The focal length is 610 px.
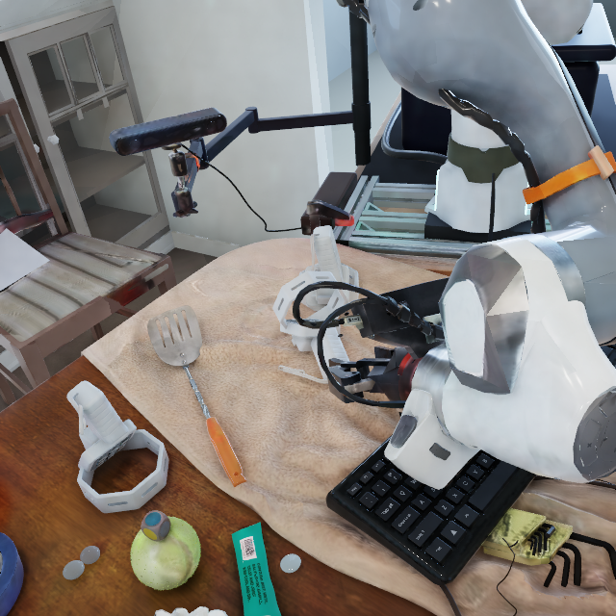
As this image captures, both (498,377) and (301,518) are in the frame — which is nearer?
(498,377)

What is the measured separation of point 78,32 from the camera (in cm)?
202.2

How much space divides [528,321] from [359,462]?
0.30 metres

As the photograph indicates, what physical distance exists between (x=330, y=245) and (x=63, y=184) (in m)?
1.58

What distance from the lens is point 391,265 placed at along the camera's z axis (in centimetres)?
98.0

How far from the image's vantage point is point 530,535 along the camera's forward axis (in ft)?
1.85

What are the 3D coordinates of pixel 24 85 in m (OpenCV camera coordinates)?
(-0.887, -0.698, 1.895)

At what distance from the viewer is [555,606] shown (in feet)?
1.69

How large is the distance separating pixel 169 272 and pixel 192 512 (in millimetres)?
1201

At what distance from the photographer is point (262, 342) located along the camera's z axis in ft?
2.77

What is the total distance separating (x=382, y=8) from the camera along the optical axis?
18.22 inches

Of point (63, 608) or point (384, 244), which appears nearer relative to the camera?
point (63, 608)

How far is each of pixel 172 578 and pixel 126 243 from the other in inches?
80.97

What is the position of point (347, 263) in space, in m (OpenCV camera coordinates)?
(0.065, -0.073, 0.989)

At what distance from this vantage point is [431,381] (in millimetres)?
514

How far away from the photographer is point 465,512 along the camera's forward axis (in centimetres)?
57.1
